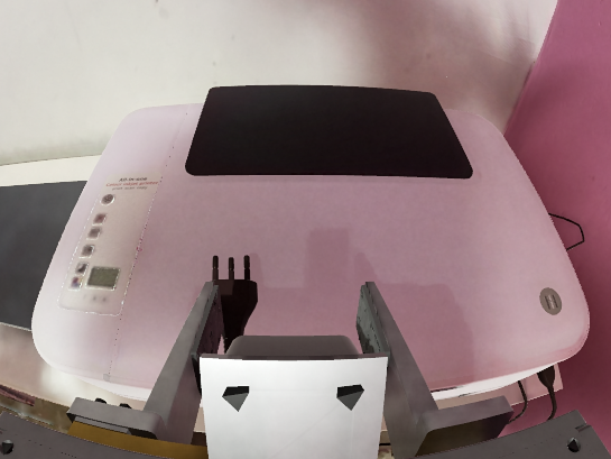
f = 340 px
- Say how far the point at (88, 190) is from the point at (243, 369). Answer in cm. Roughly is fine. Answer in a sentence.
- It's about 28cm.
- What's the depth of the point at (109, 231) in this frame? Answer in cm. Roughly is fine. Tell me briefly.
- Around 23cm.
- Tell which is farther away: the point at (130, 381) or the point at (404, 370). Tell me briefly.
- Probably the point at (130, 381).
